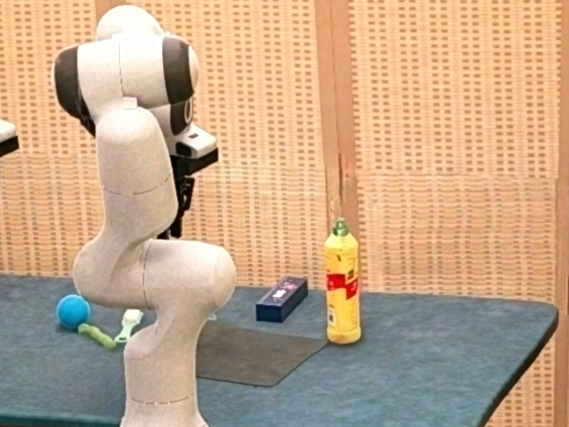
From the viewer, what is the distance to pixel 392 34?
4370 mm

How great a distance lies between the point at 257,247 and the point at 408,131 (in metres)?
0.418

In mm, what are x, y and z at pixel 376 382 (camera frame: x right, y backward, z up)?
(162, -3854, -298)

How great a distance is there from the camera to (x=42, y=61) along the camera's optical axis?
4547 mm

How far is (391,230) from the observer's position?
4.495 metres

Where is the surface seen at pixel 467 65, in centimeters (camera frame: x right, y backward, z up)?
(36.5, -435.7, 29.3)

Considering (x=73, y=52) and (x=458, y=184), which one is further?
(x=458, y=184)

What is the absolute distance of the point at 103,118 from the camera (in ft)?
10.561

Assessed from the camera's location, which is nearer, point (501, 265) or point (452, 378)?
point (452, 378)

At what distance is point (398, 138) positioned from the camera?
4.432m

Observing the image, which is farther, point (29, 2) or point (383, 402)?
point (29, 2)

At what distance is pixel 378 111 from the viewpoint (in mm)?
4424

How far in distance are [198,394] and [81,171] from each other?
92.3cm

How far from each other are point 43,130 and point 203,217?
383 millimetres

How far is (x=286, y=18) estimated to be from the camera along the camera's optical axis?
4.410 meters

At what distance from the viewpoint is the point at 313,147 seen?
4.477m

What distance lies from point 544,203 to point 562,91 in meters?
0.240

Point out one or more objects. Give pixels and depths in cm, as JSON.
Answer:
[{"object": "dark blue box", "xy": [282, 298], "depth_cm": 418.1}, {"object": "dark gray mat", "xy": [243, 359], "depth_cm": 397.8}, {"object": "yellow dish soap bottle", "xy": [338, 247], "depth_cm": 398.1}]
